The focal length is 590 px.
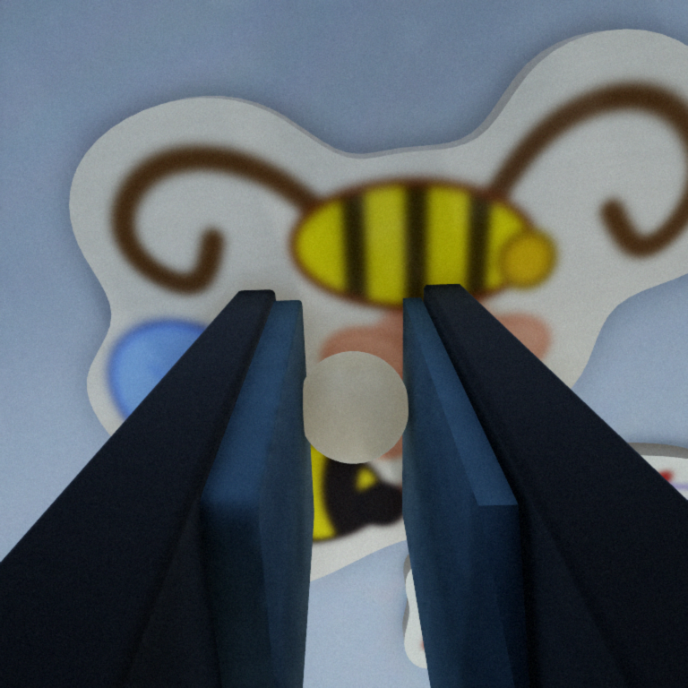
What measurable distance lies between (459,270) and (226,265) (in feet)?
0.084

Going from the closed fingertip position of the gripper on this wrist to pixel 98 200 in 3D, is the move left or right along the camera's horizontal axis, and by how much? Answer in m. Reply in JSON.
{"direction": "left", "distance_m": 0.026}

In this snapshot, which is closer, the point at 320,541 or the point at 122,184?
the point at 122,184

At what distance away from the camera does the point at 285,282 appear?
65mm

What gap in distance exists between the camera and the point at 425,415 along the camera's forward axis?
0.162ft

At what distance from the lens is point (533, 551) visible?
2.9 cm

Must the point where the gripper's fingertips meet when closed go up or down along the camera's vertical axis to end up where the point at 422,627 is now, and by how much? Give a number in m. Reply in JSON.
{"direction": "down", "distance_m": 0.019}

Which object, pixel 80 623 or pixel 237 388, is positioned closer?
pixel 80 623

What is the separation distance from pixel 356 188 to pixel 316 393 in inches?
0.84

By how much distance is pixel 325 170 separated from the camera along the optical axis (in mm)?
60

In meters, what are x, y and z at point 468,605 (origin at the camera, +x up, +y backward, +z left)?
(-0.014, -0.033, -0.007)

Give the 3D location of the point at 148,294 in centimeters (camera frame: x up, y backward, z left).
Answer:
(0.6, -6.6, 2.2)

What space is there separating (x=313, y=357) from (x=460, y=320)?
0.071ft

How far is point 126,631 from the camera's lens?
2.1cm

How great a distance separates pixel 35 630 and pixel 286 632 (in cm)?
2.3

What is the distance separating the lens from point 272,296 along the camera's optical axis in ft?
0.211

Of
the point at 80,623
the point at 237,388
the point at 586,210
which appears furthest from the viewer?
the point at 586,210

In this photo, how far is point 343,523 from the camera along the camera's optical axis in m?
0.081

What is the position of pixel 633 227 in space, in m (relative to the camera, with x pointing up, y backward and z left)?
(0.012, -0.063, -0.031)

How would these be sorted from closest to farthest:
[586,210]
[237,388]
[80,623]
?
[80,623], [237,388], [586,210]

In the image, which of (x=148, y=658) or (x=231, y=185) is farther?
(x=231, y=185)

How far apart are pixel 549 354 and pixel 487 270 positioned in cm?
1.3

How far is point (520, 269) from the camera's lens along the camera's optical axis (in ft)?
0.214

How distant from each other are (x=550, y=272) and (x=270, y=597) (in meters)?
0.047

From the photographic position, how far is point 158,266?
2.53 inches

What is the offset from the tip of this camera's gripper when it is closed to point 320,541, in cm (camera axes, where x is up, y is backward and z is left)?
(-1.9, -1.2, 0.4)

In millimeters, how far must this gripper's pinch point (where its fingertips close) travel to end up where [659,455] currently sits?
52
